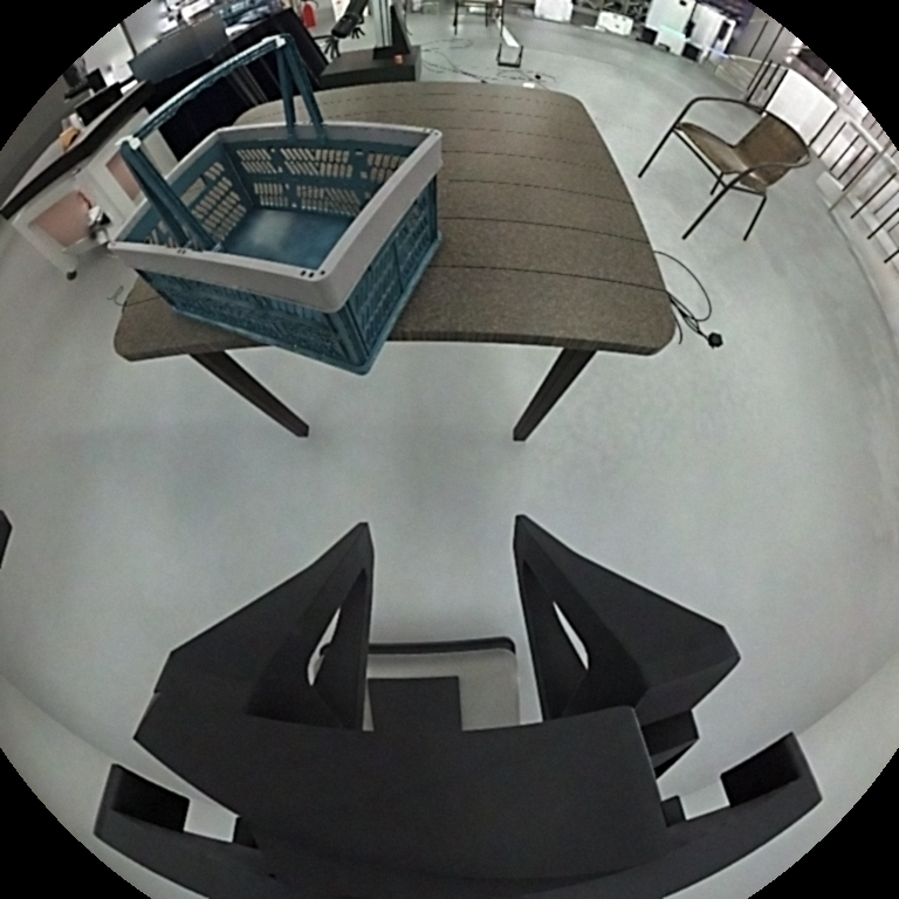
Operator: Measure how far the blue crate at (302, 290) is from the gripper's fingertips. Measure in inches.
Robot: 7.6 inches from the fingertips.
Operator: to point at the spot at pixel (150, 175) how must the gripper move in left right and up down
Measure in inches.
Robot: Shift it 7.6 inches left and 6.8 inches up.
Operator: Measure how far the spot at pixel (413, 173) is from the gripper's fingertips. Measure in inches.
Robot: It's 10.9 inches.
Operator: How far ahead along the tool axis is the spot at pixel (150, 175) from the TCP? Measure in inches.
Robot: About 5.2 inches, forward only.
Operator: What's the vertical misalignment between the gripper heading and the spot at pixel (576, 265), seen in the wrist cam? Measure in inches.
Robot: Shift 3.4 inches up to line up.
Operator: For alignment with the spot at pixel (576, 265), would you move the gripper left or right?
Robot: It's right for the spot at pixel (576, 265).
